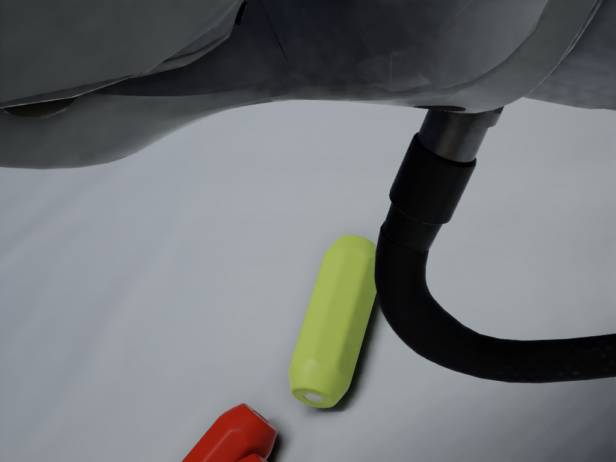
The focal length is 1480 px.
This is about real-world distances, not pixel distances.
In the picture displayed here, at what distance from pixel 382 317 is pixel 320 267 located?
2.4 cm

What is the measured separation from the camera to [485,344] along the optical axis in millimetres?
256

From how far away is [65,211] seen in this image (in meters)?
0.587

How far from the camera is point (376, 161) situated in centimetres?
48.2

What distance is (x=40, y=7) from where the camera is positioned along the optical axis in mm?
142

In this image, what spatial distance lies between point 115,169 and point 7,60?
1.433ft

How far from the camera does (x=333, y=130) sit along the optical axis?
50.6 centimetres

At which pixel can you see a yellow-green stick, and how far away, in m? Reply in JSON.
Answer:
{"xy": [339, 323], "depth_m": 0.428}

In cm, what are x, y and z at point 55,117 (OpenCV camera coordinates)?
(-2.9, -1.3, 17.1)

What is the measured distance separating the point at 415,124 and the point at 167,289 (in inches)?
4.18

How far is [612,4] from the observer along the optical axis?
18.8 cm

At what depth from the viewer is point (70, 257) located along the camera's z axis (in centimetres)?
56.6

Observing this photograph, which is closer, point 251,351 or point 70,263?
point 251,351

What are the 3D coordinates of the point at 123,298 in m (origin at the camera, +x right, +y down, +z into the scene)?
(-0.066, 0.024, 0.529)

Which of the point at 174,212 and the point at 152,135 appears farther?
the point at 174,212

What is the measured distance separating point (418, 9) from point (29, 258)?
1.335 feet

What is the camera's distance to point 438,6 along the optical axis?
19.5 cm

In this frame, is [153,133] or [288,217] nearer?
[153,133]
